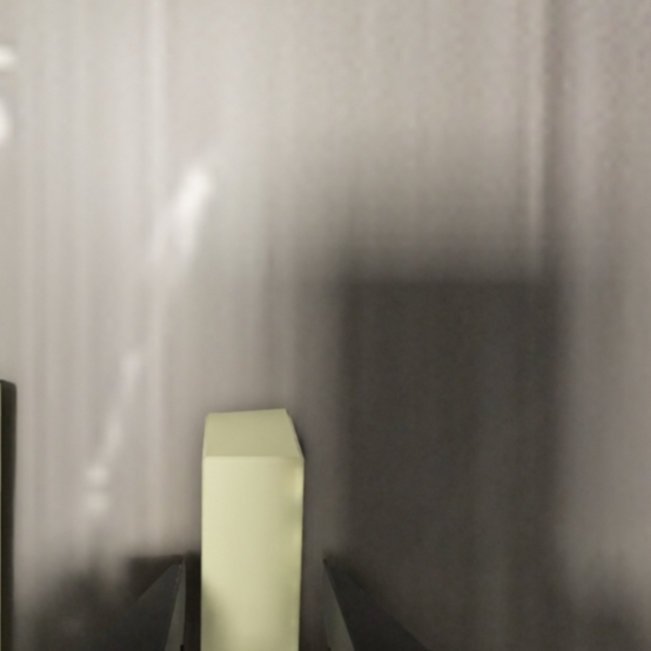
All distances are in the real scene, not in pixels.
Report the point-to-point distance between point column 246, row 466 and point column 165, row 635. 23mm.
Report the point-to-point distance between the pale yellow rectangular stick at column 246, row 504 and point column 284, row 569. 9mm.
Report the point-to-point distance between point column 230, row 450 and point column 281, row 492. 8mm.
Report the point-to-point distance between point column 165, row 578 and point column 122, row 645. 21mm.
depth from camera for the pale yellow rectangular stick at column 246, row 504 88mm.
What's the range from the camera to point column 165, row 635? 70mm.
Which one is more in the foreground, point column 230, row 450 or point column 122, row 645? Point column 122, row 645.
Less than 45mm between the lens and point column 284, row 569? No.
